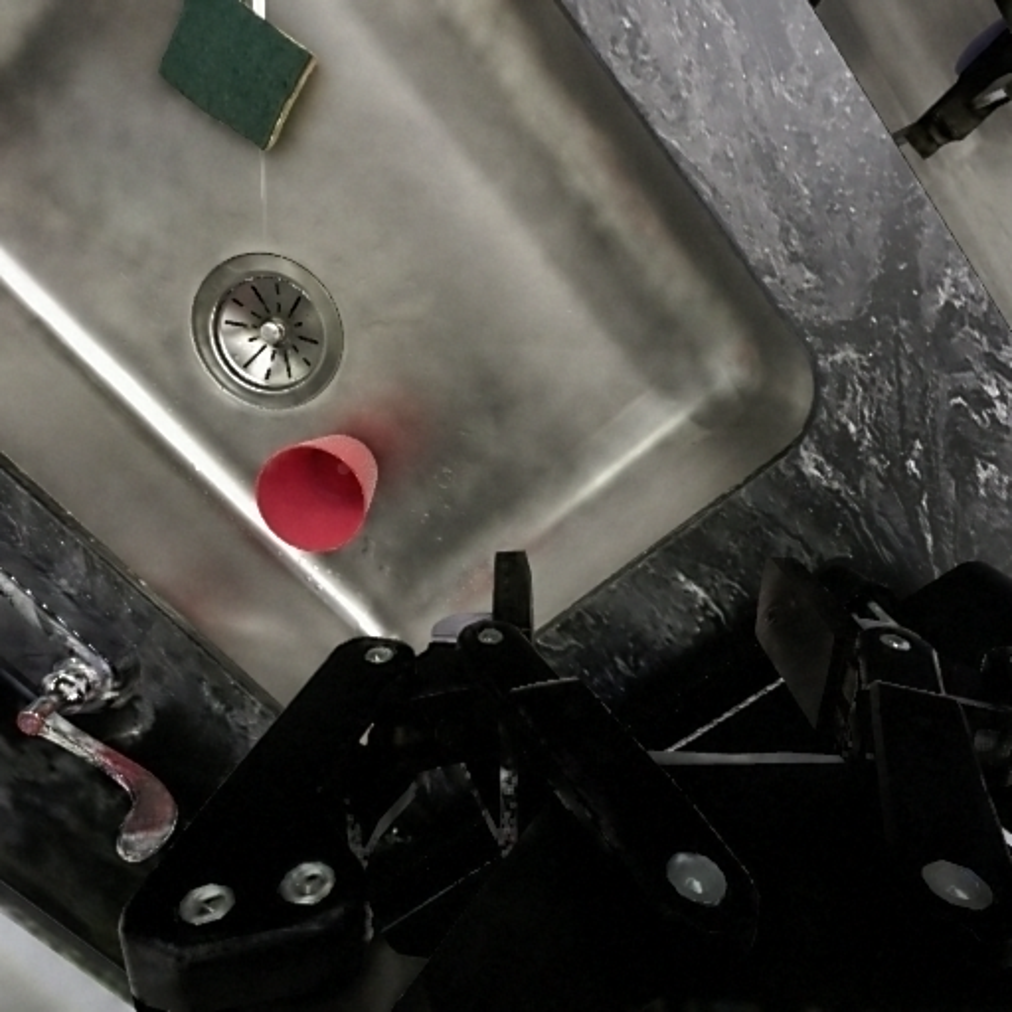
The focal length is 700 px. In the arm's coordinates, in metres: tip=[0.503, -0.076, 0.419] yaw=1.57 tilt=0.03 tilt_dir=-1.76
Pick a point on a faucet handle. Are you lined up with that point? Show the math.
Faucet handle: pixel (131, 839)
Spot straight below the gripper: (564, 366)
Offset right in the picture ≈ -0.233 m
Offset up in the picture ≈ -0.216 m
Picture right, in the arm's axes = (cos(yaw), sin(yaw)) = (cos(1.57), sin(1.57)) = (0.001, 1.000)
Picture up, in the arm's axes = (-sin(yaw), cos(yaw)) = (-1.000, 0.001)
Move = offset right × picture right + offset up × picture up = -0.233 × (0.001, 1.000) + (-0.216) × (-1.000, 0.001) = (0.216, -0.233) m
Goal = tip + move = (0.503, -0.076) + (0.216, -0.233) = (0.719, -0.309) m
Length of the move = √(0.216² + (-0.233)²) = 0.318 m
Lined up (within 0.02 m)? 0.318 ≥ 0.02, so no
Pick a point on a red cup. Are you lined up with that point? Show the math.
Red cup: pixel (291, 487)
Spot straight below the gripper: (564, 366)
Offset right in the picture ≈ -0.205 m
Offset up in the picture ≈ -0.088 m
Picture right, in the arm's axes = (cos(yaw), sin(yaw)) = (cos(1.57), sin(1.57)) = (0.001, 1.000)
Picture up, in the arm's axes = (-sin(yaw), cos(yaw)) = (-1.000, 0.001)
Move = offset right × picture right + offset up × picture up = -0.205 × (0.001, 1.000) + (-0.088) × (-1.000, 0.001) = (0.088, -0.205) m
Goal = tip + move = (0.503, -0.076) + (0.088, -0.205) = (0.591, -0.281) m
Length of the move = √(0.088² + (-0.205)²) = 0.223 m
Lined up (within 0.02 m)? 0.223 ≥ 0.02, so no
